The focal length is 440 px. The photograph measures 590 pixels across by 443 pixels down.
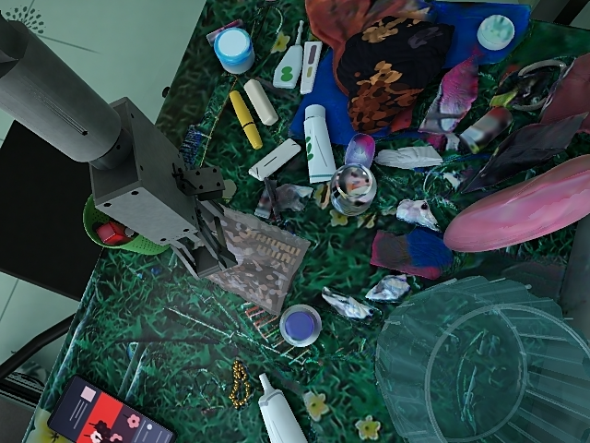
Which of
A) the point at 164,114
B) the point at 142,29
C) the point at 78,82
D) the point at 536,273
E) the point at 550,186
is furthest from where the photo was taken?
the point at 142,29

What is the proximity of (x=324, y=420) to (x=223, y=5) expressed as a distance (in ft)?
2.034

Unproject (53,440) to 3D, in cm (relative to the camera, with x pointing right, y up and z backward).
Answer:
(-31.9, -29.0, -57.9)

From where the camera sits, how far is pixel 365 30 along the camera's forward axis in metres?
0.622

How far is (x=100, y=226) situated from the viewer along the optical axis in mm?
516

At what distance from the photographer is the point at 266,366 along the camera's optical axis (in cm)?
57.4

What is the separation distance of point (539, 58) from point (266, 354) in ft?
1.847

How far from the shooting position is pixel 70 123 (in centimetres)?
27.6

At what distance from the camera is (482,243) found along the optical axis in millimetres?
477

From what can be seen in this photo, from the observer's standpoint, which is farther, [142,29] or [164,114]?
[142,29]

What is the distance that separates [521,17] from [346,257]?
430mm

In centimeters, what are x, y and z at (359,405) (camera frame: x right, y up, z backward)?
(8.3, -23.4, -55.5)

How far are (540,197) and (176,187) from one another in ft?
1.206

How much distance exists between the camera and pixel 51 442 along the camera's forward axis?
1.898 feet

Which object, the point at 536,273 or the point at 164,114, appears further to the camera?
the point at 164,114

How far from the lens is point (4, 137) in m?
1.506

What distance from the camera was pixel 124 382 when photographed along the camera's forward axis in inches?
23.05
